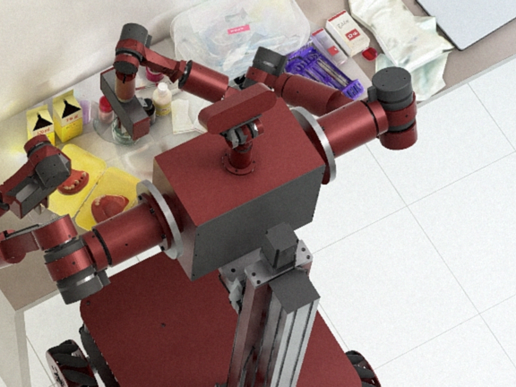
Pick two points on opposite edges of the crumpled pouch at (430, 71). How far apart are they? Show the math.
Physical size ≈ 7.9 cm
Edges: (425, 62), (439, 89)
Size in pixels = √((439 − 425)² + (89 − 62)²) = 30 px
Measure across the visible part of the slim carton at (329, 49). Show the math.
Physical size ≈ 10.7 cm
Edges: (315, 32), (342, 64)
Size in pixels = √((342 − 315)² + (64 − 32)²) = 42 px
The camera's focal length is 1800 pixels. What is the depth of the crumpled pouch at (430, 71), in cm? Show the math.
Depth = focal length × physical size / size in pixels = 1800 × 7.9 / 30 = 474.0 cm
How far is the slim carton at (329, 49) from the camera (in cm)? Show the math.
Depth = focal length × physical size / size in pixels = 1800 × 10.7 / 42 = 458.6 cm
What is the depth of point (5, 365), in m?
4.639
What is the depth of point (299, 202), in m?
3.789
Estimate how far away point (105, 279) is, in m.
3.676
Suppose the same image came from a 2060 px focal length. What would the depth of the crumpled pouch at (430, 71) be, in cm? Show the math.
Depth = focal length × physical size / size in pixels = 2060 × 7.9 / 30 = 542.5 cm
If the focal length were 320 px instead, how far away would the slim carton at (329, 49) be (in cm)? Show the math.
Depth = focal length × physical size / size in pixels = 320 × 10.7 / 42 = 81.5 cm
